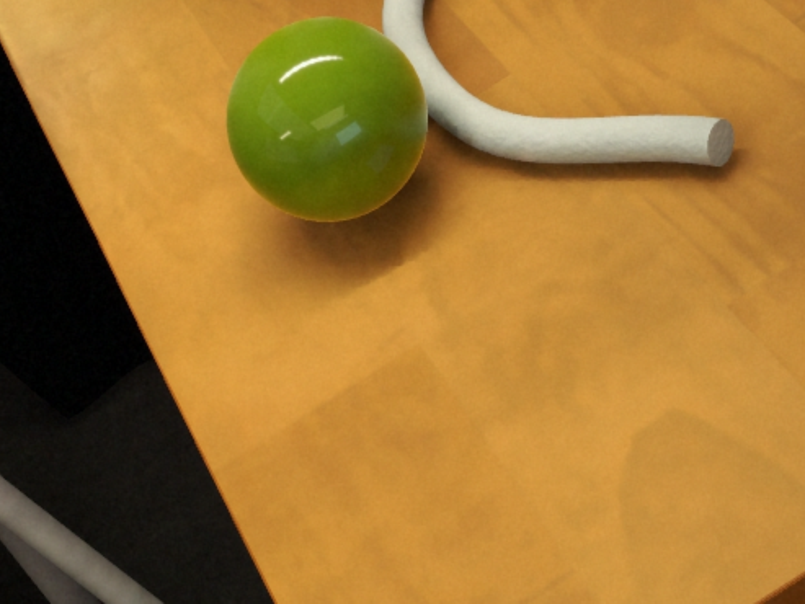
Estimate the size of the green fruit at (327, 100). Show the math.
Real size ≈ 6.4 cm
Edge pixels: (327, 16), (327, 221)
Apparent size = 221 − 16 = 205 px
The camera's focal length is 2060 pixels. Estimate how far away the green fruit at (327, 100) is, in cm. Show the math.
Depth = focal length × real size / apparent size = 2060 × 6.4 / 205 = 64.3 cm
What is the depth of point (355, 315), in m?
0.63
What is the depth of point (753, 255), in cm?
57.8
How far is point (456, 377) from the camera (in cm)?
59.6
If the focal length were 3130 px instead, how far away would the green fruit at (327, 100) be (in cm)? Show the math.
Depth = focal length × real size / apparent size = 3130 × 6.4 / 205 = 97.7 cm
